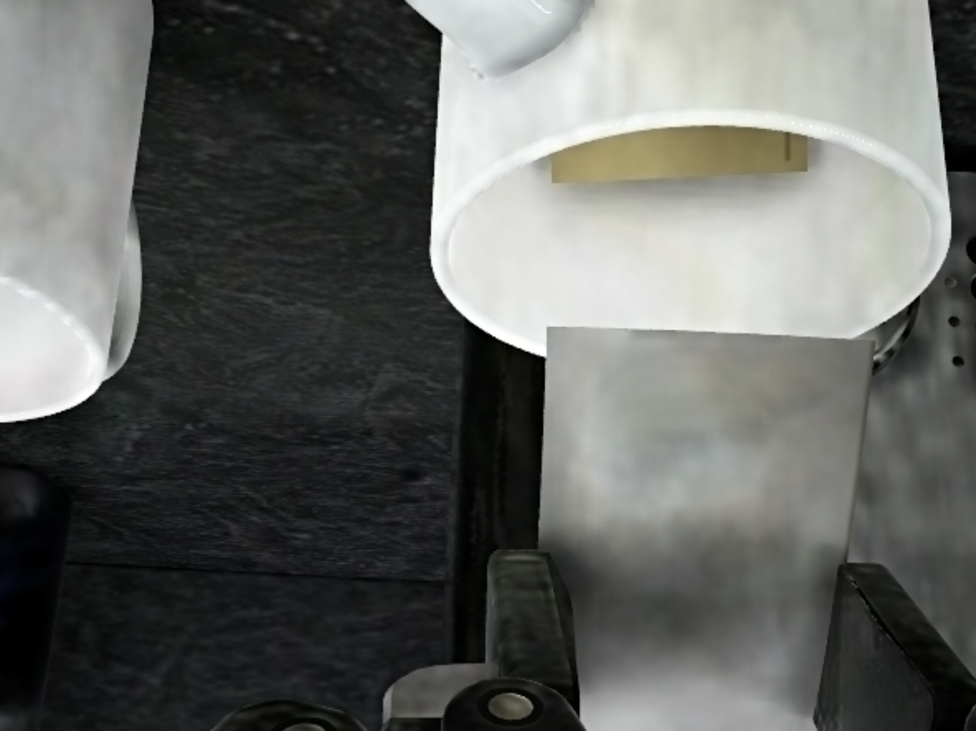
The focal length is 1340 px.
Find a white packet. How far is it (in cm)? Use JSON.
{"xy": [674, 523], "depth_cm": 16.0}
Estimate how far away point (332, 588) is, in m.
0.691
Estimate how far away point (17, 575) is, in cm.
54.6
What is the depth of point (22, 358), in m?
0.273
